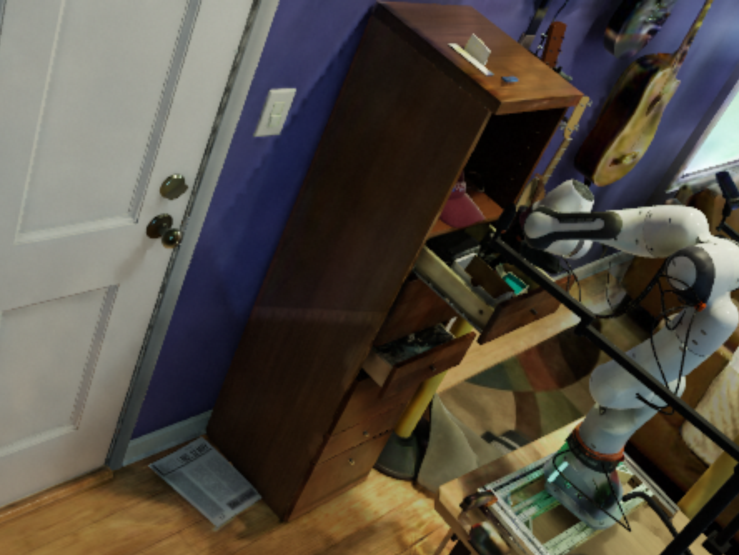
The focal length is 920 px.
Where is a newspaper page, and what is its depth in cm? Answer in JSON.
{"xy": [222, 490], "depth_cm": 274.6}
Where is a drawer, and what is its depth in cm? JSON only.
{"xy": [475, 314], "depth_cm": 219.3}
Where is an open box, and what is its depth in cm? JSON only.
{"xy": [503, 292], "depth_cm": 226.1}
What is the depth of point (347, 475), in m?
2.884
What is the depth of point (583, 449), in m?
2.137
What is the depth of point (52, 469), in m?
2.448
